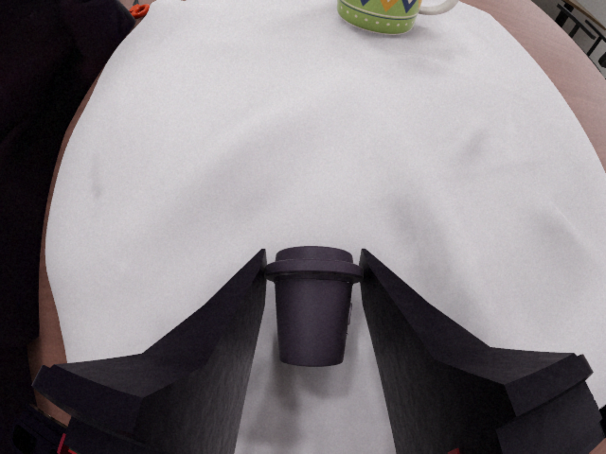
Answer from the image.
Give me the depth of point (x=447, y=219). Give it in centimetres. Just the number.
11.6
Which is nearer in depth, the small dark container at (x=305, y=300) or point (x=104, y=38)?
small dark container at (x=305, y=300)
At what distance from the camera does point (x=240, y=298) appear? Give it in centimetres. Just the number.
7.1
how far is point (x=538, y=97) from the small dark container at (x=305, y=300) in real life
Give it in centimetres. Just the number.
29.8
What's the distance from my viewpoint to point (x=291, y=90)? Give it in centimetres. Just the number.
15.8
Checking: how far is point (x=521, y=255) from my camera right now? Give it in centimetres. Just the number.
12.5
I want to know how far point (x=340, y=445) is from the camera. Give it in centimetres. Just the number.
9.4
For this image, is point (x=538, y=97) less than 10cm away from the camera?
no
